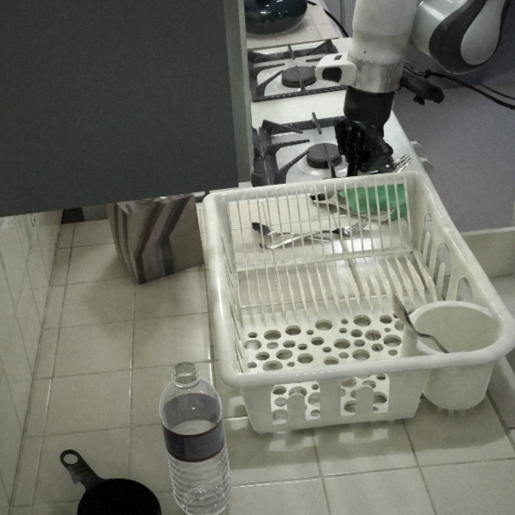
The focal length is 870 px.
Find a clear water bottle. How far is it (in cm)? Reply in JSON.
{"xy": [180, 422], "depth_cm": 87.0}
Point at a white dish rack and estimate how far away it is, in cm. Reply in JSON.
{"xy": [403, 385], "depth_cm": 99.5}
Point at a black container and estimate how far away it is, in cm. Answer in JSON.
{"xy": [114, 494], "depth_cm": 96.1}
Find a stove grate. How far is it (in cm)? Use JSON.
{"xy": [325, 123], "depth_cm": 176.8}
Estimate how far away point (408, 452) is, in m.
1.001
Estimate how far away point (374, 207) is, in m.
1.443
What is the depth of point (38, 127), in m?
0.611
